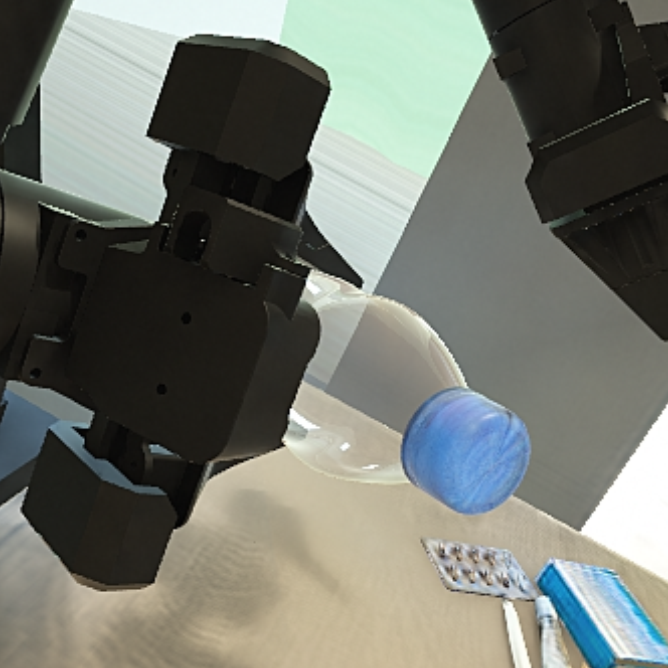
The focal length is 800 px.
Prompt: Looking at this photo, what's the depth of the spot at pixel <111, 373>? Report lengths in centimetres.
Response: about 21.7 centimetres

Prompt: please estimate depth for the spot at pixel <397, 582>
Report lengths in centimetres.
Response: about 59.9 centimetres

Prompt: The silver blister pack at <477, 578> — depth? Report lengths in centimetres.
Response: about 64.7 centimetres

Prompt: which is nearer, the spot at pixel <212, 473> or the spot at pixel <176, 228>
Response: the spot at pixel <176, 228>

